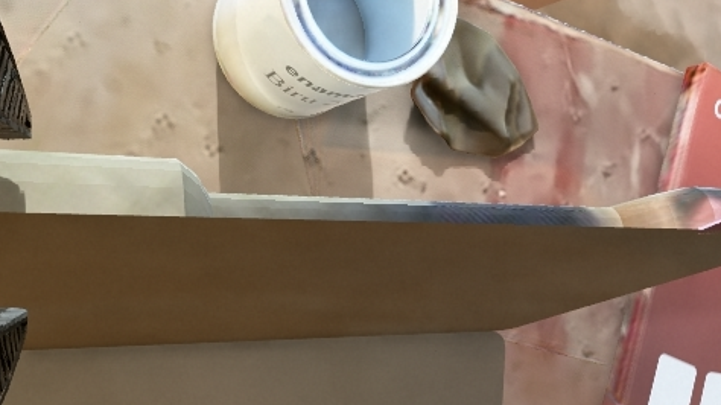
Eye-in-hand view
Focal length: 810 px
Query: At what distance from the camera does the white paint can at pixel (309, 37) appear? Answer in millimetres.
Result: 433
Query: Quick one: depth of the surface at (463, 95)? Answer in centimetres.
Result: 59.1
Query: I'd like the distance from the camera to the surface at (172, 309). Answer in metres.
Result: 0.340
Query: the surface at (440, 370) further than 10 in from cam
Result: Yes
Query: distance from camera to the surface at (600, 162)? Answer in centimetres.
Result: 67.2
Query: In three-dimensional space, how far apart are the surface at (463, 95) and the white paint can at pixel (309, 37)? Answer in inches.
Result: 7.4
